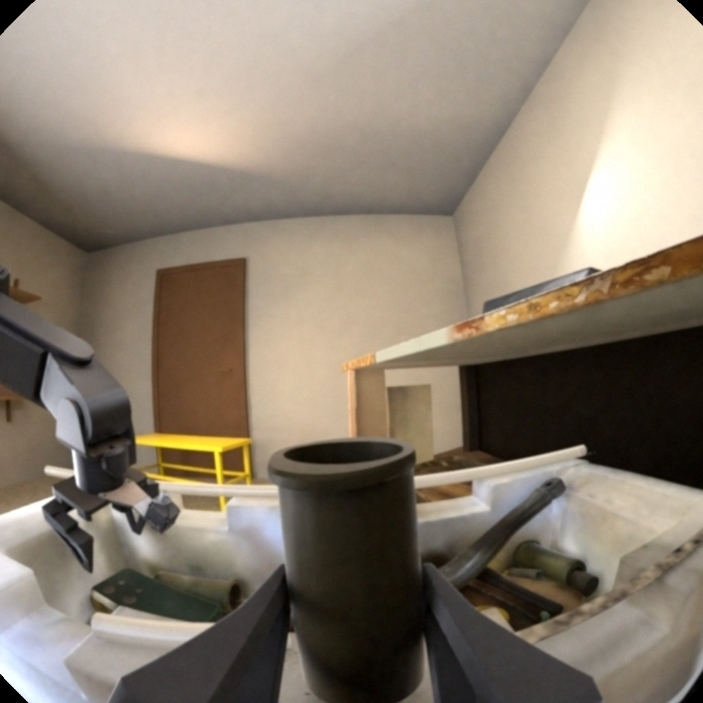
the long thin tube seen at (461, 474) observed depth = 0.397 metres
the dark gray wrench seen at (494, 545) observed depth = 0.303 metres
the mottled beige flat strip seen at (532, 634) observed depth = 0.103 metres
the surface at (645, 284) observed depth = 0.218 metres
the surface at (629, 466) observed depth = 0.669 metres
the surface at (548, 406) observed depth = 1.017 metres
